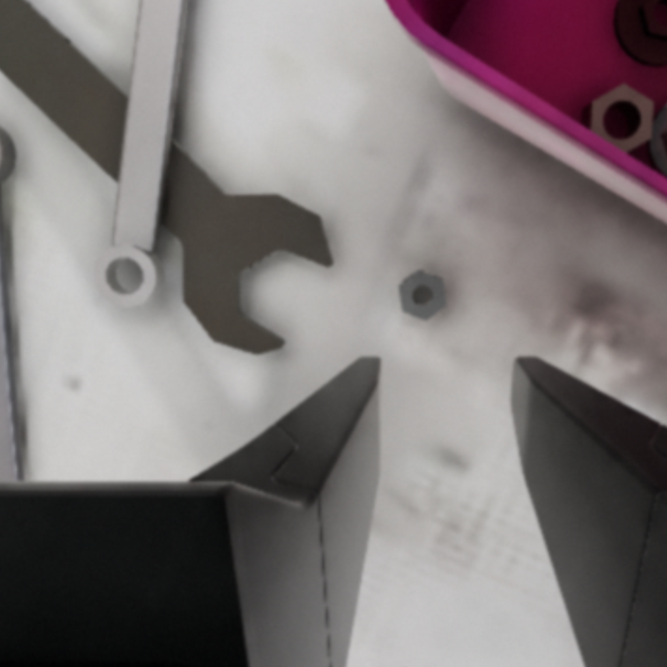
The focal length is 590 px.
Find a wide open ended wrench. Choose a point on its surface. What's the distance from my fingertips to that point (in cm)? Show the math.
Where the fingertips would meet: at (446, 383), depth ≈ 11.2 cm
Wide open ended wrench: at (51, 59), depth ≈ 14.9 cm
Ahead = object depth − fingertip depth = 14.9 − 11.2 = 3.7 cm
Right of the fingertips ≈ -9.5 cm
Down from the fingertips ≈ -7.7 cm
Total distance = √(ahead² + right² + down²) = √(3.7² + (-9.5)² + (-7.7)²) = 12.8 cm
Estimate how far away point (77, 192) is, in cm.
15.8
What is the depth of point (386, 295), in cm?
16.1
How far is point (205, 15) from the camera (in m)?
0.152
